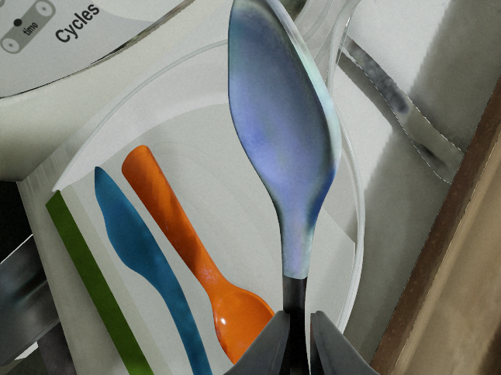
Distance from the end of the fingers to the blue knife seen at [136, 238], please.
20.2 cm.
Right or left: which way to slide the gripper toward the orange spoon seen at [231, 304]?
Left.
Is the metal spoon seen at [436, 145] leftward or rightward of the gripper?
Right.
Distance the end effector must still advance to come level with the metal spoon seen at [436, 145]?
12.3 cm.
